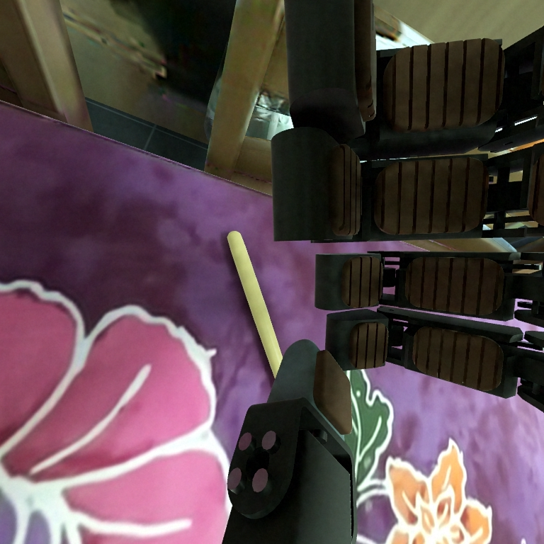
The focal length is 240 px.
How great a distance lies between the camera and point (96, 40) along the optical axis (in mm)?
823

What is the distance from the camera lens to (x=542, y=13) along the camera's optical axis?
67.4 centimetres

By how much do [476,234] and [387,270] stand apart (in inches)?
1.34

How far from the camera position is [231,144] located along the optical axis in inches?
7.23

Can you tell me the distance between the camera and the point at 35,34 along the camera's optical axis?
0.419 feet

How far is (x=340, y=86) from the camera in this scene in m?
0.037

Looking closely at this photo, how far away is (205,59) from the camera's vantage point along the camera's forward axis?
0.846 m

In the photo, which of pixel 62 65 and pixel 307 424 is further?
pixel 62 65

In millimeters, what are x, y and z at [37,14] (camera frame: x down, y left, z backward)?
(-135, 123, -125)

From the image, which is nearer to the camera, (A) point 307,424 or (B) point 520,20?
(A) point 307,424

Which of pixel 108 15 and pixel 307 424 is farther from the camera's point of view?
pixel 108 15

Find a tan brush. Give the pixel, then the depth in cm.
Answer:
(256, 299), 14.9 cm

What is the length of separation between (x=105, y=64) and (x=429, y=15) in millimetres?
1096

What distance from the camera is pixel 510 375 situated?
76 mm

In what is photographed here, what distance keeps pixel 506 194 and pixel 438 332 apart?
47 mm

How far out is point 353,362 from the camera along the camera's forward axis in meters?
0.088

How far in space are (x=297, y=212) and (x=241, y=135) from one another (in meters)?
0.164

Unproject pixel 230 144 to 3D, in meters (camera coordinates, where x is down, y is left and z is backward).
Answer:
(-0.098, 0.032, -0.184)
